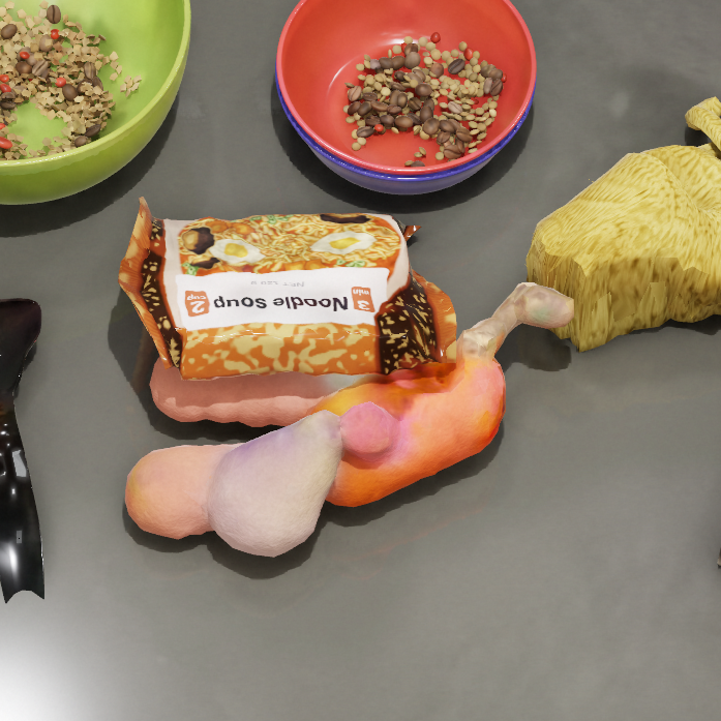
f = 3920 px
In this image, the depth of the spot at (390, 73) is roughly seven feet.
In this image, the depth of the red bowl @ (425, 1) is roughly seven feet.
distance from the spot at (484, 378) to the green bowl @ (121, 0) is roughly one foot
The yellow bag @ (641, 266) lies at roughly seven feet from the camera.
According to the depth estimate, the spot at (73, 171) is seven feet from the camera.
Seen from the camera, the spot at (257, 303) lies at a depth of seven feet.
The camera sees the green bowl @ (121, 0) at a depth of seven feet.
